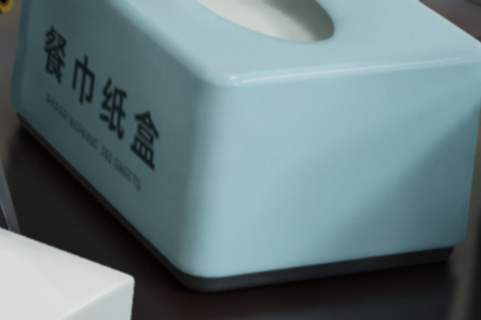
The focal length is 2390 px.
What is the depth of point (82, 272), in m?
0.695
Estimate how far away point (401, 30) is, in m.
0.807
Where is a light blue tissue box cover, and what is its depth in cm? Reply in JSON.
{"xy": [192, 106], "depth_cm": 76.8}
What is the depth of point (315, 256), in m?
0.799
